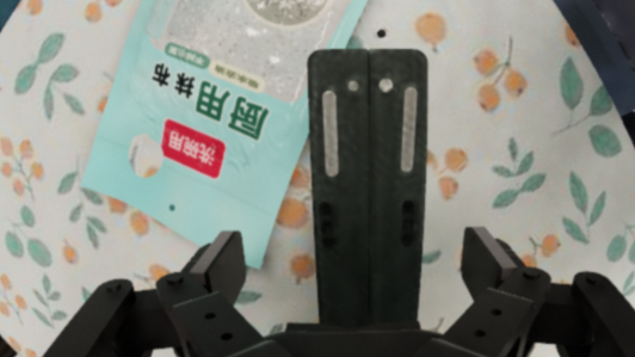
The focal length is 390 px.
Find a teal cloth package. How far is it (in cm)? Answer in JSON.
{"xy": [234, 49], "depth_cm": 25.4}
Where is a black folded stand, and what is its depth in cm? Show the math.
Position in the image: (347, 116)
Endpoints: (311, 188), (425, 188)
Size in the image = 425 − 311 = 114 px
Real size ≈ 6.1 cm
Depth = focal length × real size ÷ size in the image = 390 × 6.1 ÷ 114 = 20.9 cm
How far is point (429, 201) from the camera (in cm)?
31.4
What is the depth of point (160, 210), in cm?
30.1
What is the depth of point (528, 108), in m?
0.295
